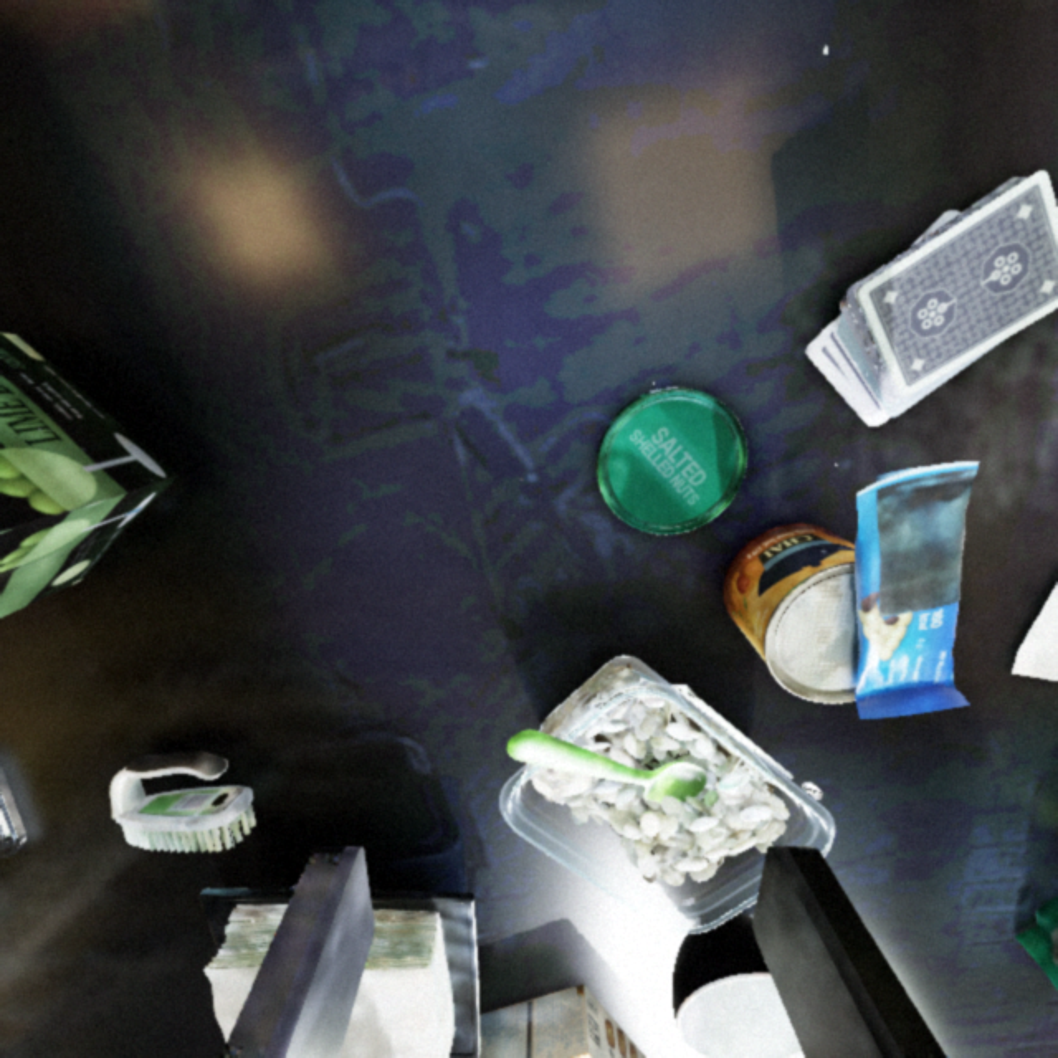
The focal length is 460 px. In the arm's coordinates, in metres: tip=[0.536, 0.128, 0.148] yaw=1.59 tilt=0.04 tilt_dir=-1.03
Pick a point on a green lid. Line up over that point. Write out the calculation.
Green lid: at (673, 473)
Where the gripper would land: (549, 508)
Error right in the picture ~ 0.072 m
Error up in the picture ~ 0.025 m
Picture right, in the arm's axes = (cos(yaw), sin(yaw)) = (cos(1.59), sin(1.59)) = (-0.019, 1.000)
Picture up, in the arm's axes = (-sin(yaw), cos(yaw)) = (-1.000, -0.019)
Move = error right * picture right + error up * picture up = 0.072 * (-0.019, 1.000) + 0.025 * (-1.000, -0.019) = (-0.026, 0.072) m
New position = tip + move = (0.536, 0.128) + (-0.026, 0.072) = (0.510, 0.200) m
Length of the move = sqrt((-0.026)**2 + 0.072**2) = 0.077 m
Lined up before moving (within 0.02 m)? 0.077 >= 0.02, so no
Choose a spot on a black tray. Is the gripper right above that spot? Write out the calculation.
Black tray: at (410, 898)
Where the gripper would land: (549, 508)
Error right in the picture ~ -0.102 m
Error up in the picture ~ -0.303 m
Picture right, in the arm's axes = (cos(yaw), sin(yaw)) = (cos(1.59), sin(1.59)) = (-0.019, 1.000)
Picture up, in the arm's axes = (-sin(yaw), cos(yaw)) = (-1.000, -0.019)
Move = error right * picture right + error up * picture up = -0.102 * (-0.019, 1.000) + (-0.303) * (-1.000, -0.019) = (0.305, -0.096) m
New position = tip + move = (0.536, 0.128) + (0.305, -0.096) = (0.841, 0.032) m
Length of the move = sqrt(0.305**2 + (-0.096)**2) = 0.320 m
Lined up (within 0.02 m)? 0.320 >= 0.02, so no
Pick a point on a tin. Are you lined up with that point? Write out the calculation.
Tin: at (784, 554)
Where the gripper would land: (549, 508)
Error right in the picture ~ 0.133 m
Error up in the picture ~ -0.016 m
Picture right, in the arm's axes = (cos(yaw), sin(yaw)) = (cos(1.59), sin(1.59)) = (-0.019, 1.000)
Picture up, in the arm's axes = (-sin(yaw), cos(yaw)) = (-1.000, -0.019)
Move = error right * picture right + error up * picture up = 0.133 * (-0.019, 1.000) + (-0.016) * (-1.000, -0.019) = (0.013, 0.133) m
New position = tip + move = (0.536, 0.128) + (0.013, 0.133) = (0.549, 0.261) m
Length of the move = sqrt(0.013**2 + 0.133**2) = 0.134 m
Lined up (within 0.02 m)? 0.134 >= 0.02, so no
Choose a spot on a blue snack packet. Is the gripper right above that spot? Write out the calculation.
Blue snack packet: at (924, 569)
Where the gripper would land: (549, 508)
Error right in the picture ~ 0.171 m
Error up in the picture ~ -0.003 m
Picture right, in the arm's axes = (cos(yaw), sin(yaw)) = (cos(1.59), sin(1.59)) = (-0.019, 1.000)
Picture up, in the arm's axes = (-sin(yaw), cos(yaw)) = (-1.000, -0.019)
Move = error right * picture right + error up * picture up = 0.171 * (-0.019, 1.000) + (-0.003) * (-1.000, -0.019) = (0.000, 0.171) m
New position = tip + move = (0.536, 0.128) + (0.000, 0.171) = (0.536, 0.299) m
Length of the move = sqrt(0.000**2 + 0.171**2) = 0.171 m
Lined up (within 0.02 m)? 0.171 >= 0.02, so no
